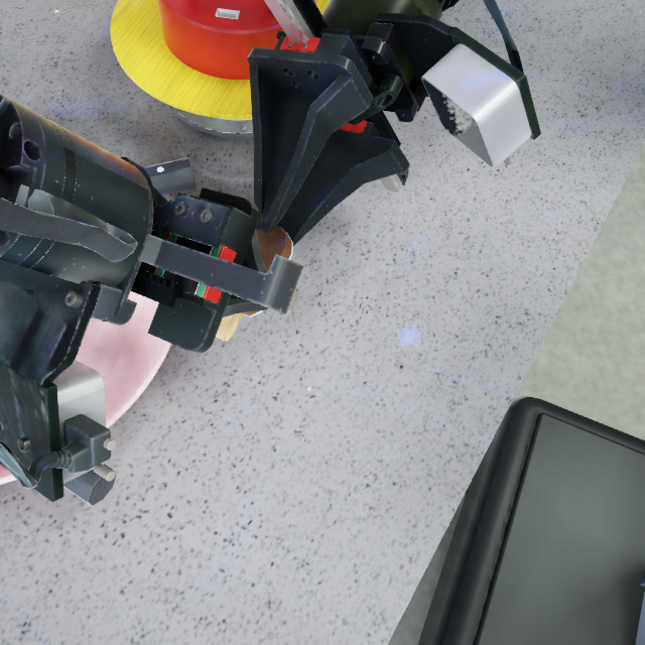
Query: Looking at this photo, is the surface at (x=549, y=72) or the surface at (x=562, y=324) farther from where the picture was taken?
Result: the surface at (x=562, y=324)
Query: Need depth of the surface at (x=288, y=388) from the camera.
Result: 40.9 centimeters
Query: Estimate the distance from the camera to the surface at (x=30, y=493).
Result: 36.9 centimeters
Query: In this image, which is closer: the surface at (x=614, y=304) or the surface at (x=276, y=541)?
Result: the surface at (x=276, y=541)
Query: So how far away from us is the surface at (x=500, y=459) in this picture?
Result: 99.1 centimeters
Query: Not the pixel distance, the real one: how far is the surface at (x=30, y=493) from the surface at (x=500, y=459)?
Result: 75.1 centimeters
